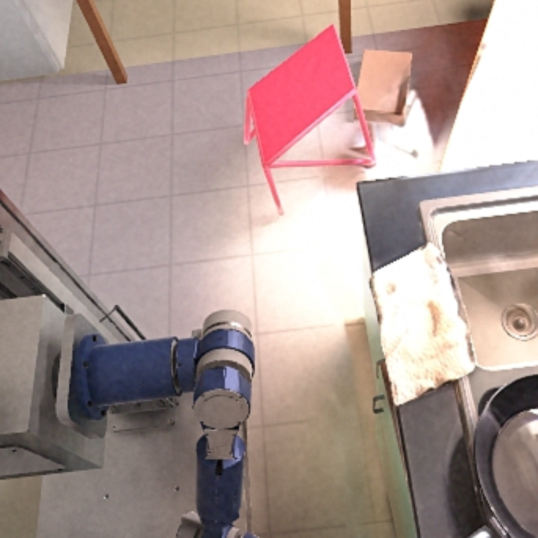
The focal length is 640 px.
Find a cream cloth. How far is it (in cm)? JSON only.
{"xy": [433, 337], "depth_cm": 130.7}
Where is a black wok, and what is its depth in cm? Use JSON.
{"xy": [501, 409], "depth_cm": 120.7}
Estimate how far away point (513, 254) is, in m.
1.59
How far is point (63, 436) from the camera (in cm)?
86.6
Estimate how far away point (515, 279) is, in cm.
156.4
